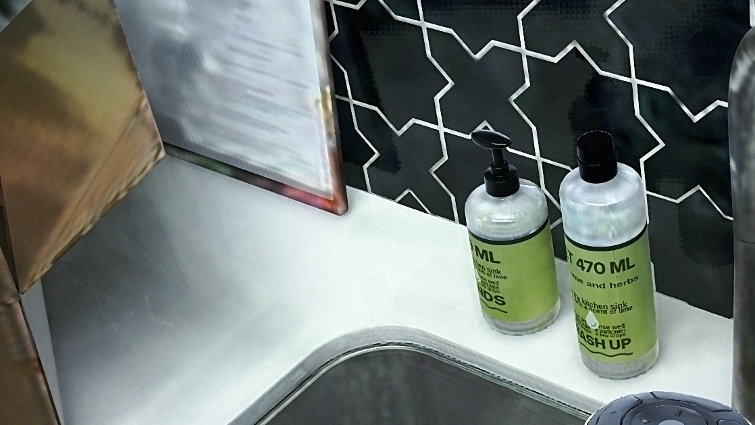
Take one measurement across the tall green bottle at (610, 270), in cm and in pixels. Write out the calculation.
Real size ≈ 6.3 cm
Opposite edges: (569, 276), (650, 266)
Size in the image = √((650 - 569)² + (276 - 266)²) = 82 px
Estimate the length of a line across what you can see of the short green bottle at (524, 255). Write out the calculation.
Real size ≈ 6.7 cm
Opposite edges: (473, 263), (553, 251)
Size in the image = √((553 - 473)² + (263 - 251)²) = 81 px
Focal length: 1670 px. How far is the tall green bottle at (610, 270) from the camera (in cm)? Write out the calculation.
Depth = focal length · real size / size in the image = 1670 · 6.3 / 82 = 128.3 cm
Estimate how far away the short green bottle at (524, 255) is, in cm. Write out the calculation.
Depth = focal length · real size / size in the image = 1670 · 6.7 / 81 = 138.1 cm
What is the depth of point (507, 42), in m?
1.362
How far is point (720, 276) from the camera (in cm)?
134.8
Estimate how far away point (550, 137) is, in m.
1.391
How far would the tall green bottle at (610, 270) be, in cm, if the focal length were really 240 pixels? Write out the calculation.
Depth = focal length · real size / size in the image = 240 · 6.3 / 82 = 18.4 cm
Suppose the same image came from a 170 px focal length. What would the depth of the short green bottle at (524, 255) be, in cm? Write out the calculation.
Depth = focal length · real size / size in the image = 170 · 6.7 / 81 = 14.1 cm
